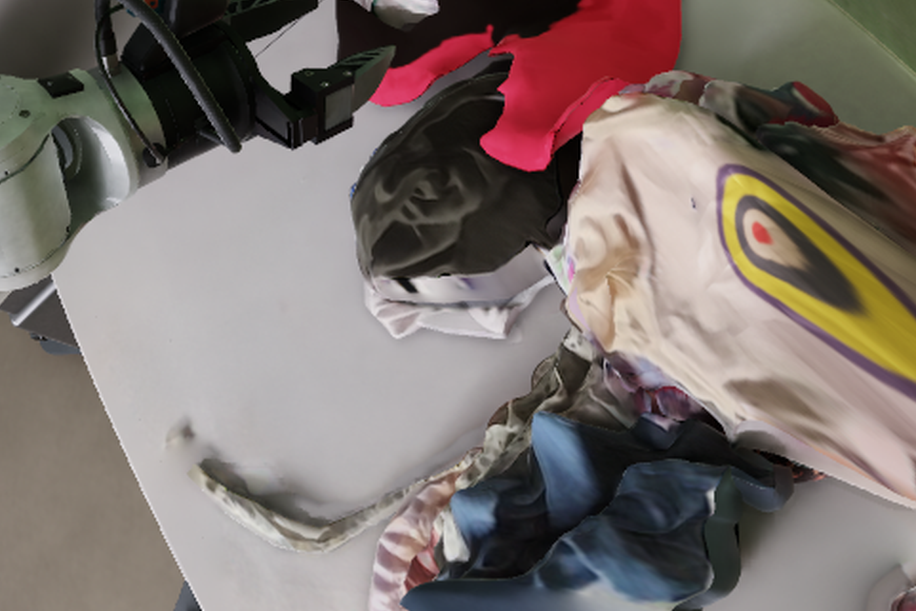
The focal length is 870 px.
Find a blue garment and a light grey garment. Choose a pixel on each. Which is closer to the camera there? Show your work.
Blue garment: pixel (560, 579), depth ≈ 43.7 cm
Light grey garment: pixel (482, 316), depth ≈ 65.2 cm
Compare the depths: 43.7 < 65.2
Closer: blue garment
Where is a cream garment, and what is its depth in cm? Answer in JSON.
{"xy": [656, 210], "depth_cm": 48.2}
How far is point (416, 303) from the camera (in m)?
0.678
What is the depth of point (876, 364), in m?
0.438
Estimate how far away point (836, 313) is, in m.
0.436
